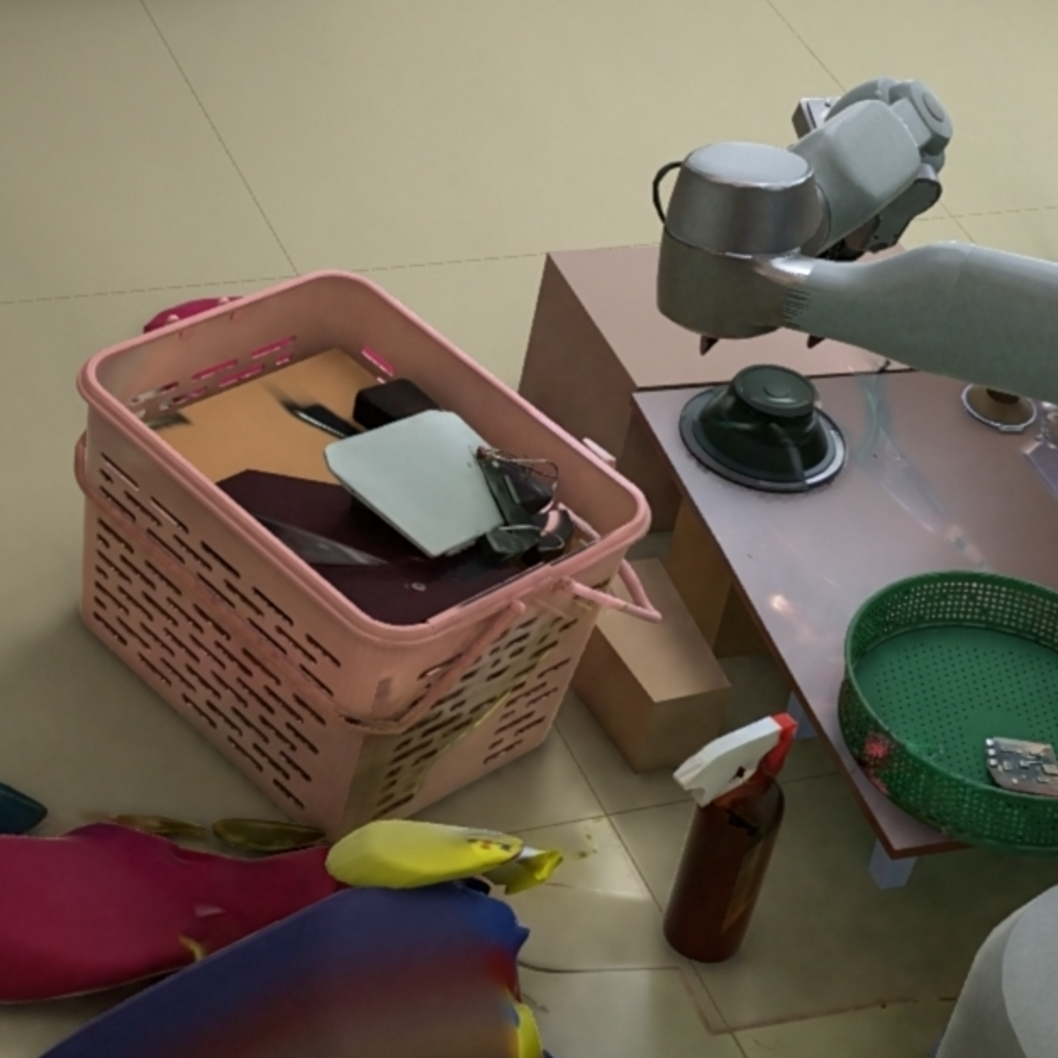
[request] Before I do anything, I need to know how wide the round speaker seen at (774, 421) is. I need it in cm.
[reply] 12 cm
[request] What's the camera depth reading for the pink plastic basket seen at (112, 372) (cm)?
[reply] 243 cm
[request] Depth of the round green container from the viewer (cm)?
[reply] 224 cm
